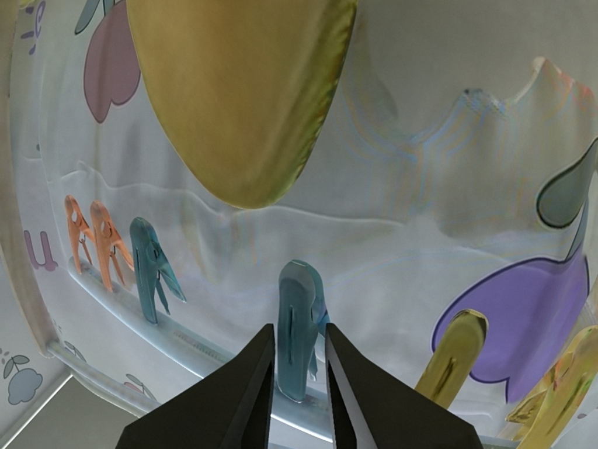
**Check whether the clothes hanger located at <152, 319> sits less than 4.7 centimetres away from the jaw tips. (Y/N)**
N

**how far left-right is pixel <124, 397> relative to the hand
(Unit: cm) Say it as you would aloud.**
Left fifteen centimetres

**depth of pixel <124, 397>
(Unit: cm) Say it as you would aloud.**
Nineteen centimetres

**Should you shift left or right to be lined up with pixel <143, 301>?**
Left

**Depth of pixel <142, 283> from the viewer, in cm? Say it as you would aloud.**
Fourteen centimetres

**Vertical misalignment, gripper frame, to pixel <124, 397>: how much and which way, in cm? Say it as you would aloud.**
Down twelve centimetres

